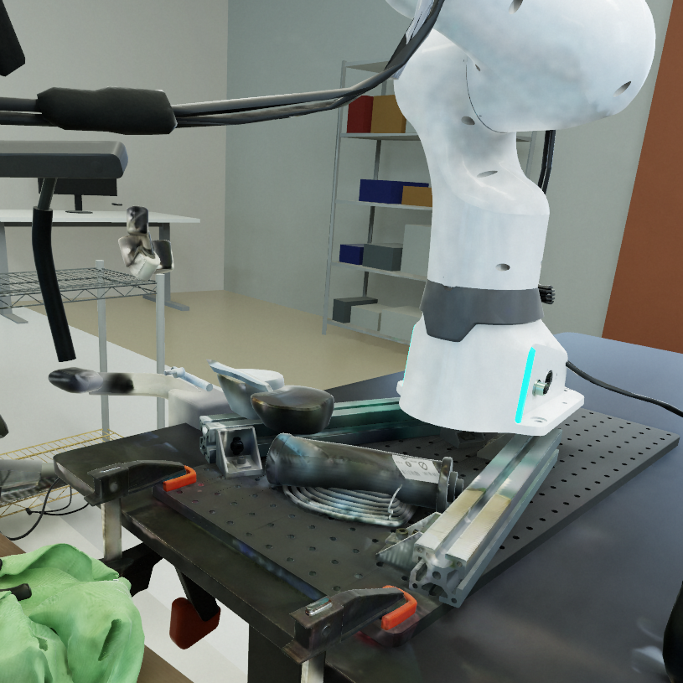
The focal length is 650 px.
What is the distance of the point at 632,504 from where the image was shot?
67.5cm

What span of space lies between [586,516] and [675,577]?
0.11m

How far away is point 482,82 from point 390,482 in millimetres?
356

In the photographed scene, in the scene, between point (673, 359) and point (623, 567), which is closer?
point (623, 567)

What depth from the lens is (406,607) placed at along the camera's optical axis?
435 mm

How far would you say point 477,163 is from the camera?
646mm

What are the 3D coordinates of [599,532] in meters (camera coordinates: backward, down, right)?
(-0.609, 0.180, 0.240)

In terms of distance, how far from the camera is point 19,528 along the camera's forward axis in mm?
1835

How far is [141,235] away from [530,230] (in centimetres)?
40.6

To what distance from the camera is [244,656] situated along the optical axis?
1.40m

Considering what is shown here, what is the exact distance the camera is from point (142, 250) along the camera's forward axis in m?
0.71

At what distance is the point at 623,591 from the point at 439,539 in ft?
0.55

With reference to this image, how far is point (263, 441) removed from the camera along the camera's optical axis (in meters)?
0.70

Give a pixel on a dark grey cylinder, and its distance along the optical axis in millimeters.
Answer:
(376, 478), 583 millimeters

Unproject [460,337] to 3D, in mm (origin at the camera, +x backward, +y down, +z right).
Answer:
(-644, -2, 114)

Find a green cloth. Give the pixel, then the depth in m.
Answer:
[31,654], 0.349 m

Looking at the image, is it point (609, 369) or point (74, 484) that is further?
point (609, 369)

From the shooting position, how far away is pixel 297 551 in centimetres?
51.4

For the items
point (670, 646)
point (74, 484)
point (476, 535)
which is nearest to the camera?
point (670, 646)
